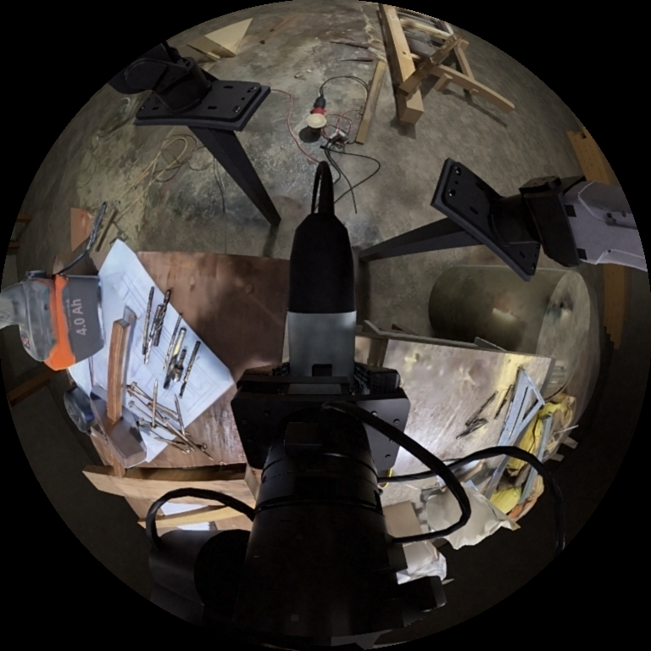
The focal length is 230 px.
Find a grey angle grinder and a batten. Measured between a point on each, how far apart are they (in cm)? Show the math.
Grey angle grinder: pixel (321, 260), depth ~ 16.0 cm
Batten: pixel (366, 118), depth ~ 85.5 cm
Offset in the image plane ~ 111.9 cm
Depth offset = 85.5 - 16.0 = 69.5 cm
Straight-line distance = sqrt(offset in the image plane**2 + depth offset**2) = sqrt(111.9**2 + 69.5**2) = 131.7 cm
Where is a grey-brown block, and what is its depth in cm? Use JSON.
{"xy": [127, 442], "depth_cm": 20.5}
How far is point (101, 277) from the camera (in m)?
0.204
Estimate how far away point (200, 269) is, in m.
0.221
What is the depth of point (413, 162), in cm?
94.9
